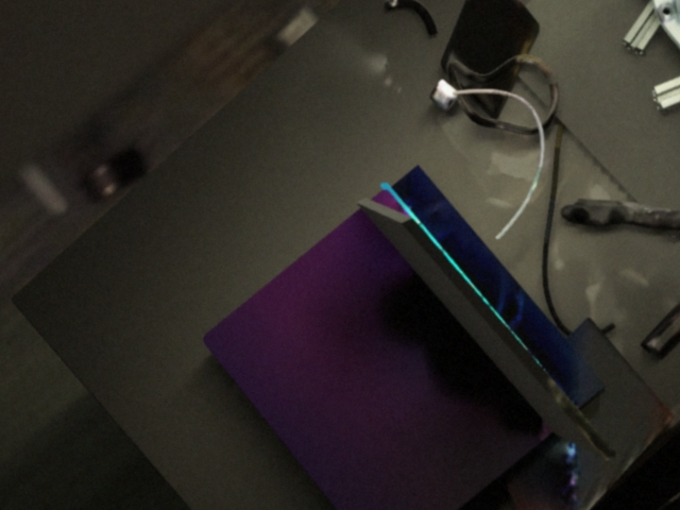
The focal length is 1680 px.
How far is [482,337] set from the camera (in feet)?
5.473

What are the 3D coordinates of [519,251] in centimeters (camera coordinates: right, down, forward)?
(20.2, -0.4, 189.6)

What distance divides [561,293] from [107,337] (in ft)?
1.703

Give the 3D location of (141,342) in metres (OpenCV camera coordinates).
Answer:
(-0.227, 0.100, 1.927)

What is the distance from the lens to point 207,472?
1.898 meters

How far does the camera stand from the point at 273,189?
76.21 inches

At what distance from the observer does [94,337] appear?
193.3 centimetres

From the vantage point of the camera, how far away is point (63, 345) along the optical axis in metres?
1.936

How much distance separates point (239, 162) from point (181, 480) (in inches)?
14.59

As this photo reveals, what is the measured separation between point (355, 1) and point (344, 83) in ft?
0.321

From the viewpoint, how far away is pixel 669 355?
186.2 centimetres

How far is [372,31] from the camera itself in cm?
195.0

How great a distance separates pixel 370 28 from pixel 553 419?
54.6 centimetres

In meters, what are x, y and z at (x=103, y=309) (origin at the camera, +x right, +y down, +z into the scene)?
(-0.272, 0.063, 1.937)

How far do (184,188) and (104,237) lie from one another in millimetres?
108

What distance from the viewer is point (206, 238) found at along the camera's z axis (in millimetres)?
1936

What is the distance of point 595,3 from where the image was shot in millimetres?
1914

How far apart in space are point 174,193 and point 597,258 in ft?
1.605
